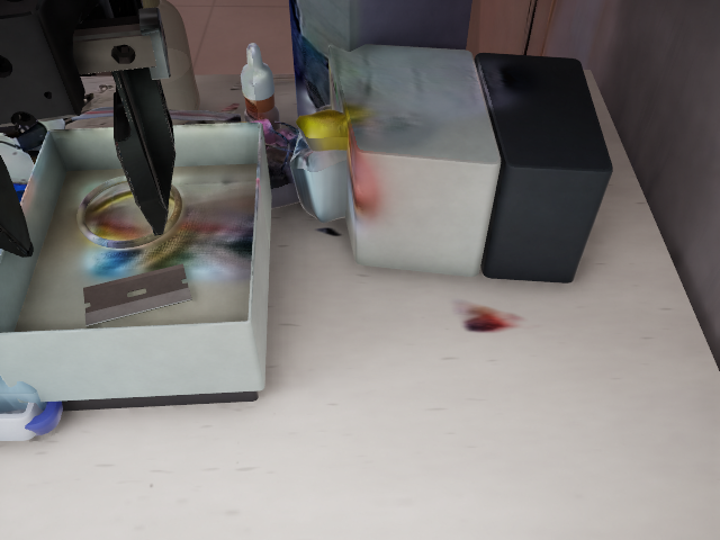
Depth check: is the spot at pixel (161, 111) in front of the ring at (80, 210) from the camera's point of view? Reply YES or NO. YES
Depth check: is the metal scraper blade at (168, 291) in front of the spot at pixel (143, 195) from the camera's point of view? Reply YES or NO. NO
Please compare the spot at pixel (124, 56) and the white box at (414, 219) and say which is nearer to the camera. the spot at pixel (124, 56)
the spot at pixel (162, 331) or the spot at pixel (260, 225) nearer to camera the spot at pixel (162, 331)
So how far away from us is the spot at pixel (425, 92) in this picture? 30.0 centimeters
